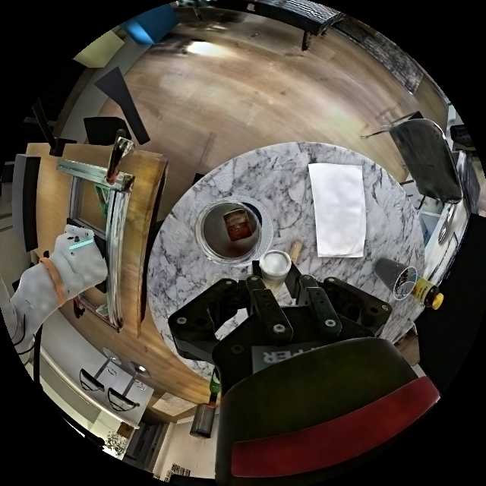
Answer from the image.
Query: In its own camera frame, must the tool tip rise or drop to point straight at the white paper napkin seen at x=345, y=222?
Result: up
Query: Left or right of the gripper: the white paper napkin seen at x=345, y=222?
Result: right
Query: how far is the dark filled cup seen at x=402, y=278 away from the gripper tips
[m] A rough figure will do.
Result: 0.43
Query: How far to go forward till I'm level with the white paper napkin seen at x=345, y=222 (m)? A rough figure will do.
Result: 0.22
